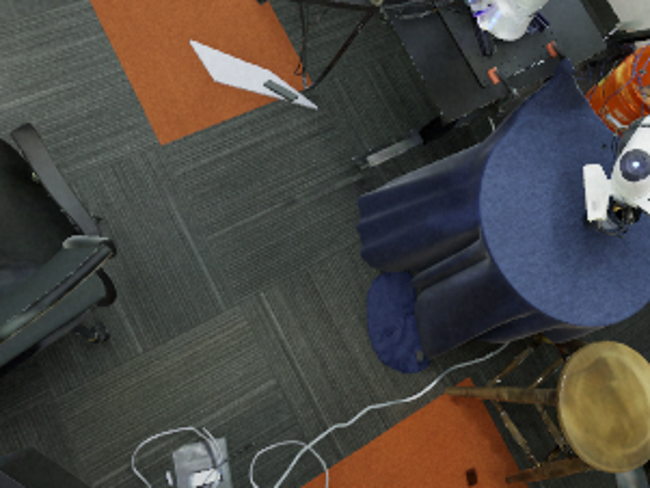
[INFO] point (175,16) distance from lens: 2.4m
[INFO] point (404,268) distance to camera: 2.4m
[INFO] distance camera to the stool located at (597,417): 1.9m
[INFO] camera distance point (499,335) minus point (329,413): -0.3m
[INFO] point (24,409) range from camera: 2.1m
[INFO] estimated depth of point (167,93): 2.4m
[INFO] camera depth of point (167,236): 2.3m
